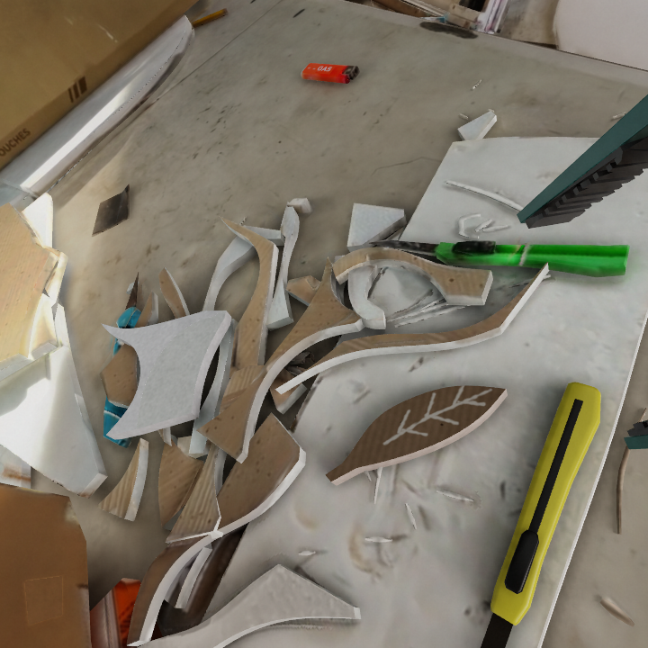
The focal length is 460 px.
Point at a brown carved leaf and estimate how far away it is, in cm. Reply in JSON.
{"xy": [406, 427], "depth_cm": 27.2}
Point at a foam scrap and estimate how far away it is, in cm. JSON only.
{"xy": [334, 315], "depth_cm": 33.8}
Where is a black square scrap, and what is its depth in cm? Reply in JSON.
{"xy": [108, 212], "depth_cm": 63.5}
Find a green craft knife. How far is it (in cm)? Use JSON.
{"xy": [582, 254], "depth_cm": 28.1}
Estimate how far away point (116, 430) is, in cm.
35.9
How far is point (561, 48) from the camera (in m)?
1.529
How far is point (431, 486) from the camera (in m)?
0.258
